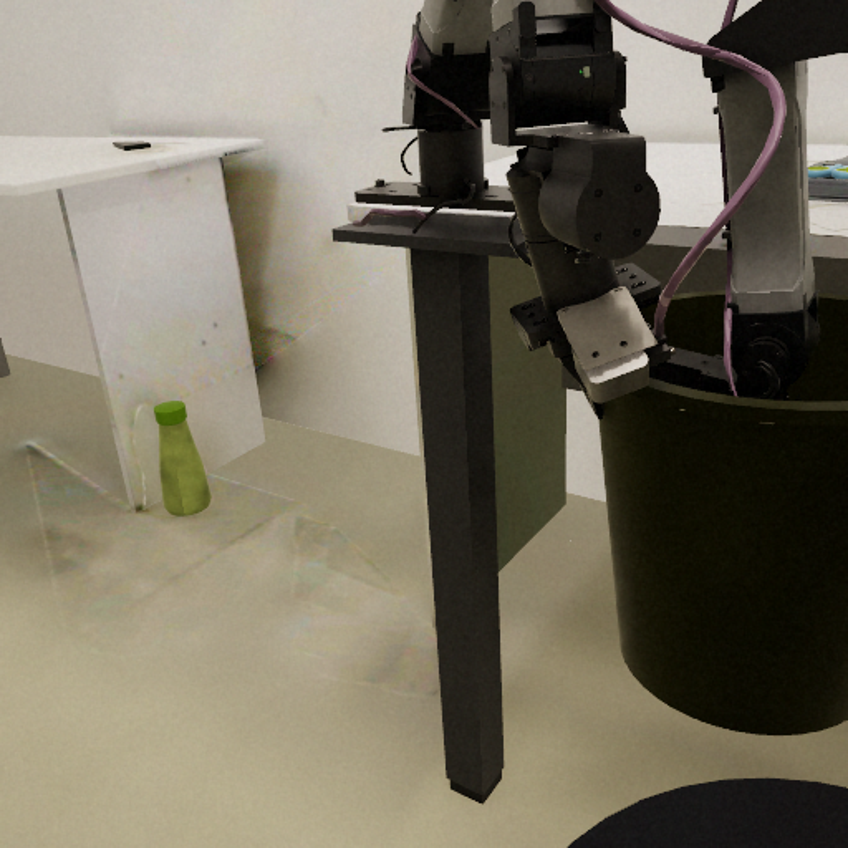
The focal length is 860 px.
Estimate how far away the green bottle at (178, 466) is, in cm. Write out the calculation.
True size ≈ 20.3 cm
Endpoints: (168, 425), (191, 515)
Apparent size = √((191 − 168)² + (515 − 425)²) = 93 px
Distance = focal length × true size ÷ apparent size = 860 × 20.3 ÷ 93 = 187.7 cm
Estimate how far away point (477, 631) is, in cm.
100.1
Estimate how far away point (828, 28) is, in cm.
56.3
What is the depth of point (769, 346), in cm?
66.0
